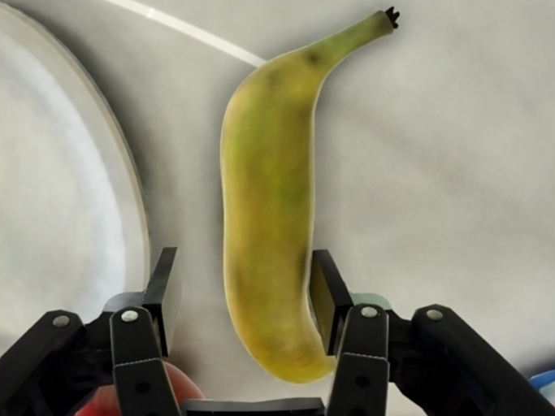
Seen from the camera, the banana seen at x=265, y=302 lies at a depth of 14.3 centimeters.
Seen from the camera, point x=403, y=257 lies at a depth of 18.3 centimeters.
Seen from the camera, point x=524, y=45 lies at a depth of 14.6 centimeters.
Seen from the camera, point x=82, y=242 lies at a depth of 16.3 centimeters.
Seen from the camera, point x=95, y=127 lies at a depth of 12.7 centimeters.
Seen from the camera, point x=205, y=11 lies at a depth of 13.4 centimeters.
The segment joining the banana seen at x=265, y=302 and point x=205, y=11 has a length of 11.7 centimeters.
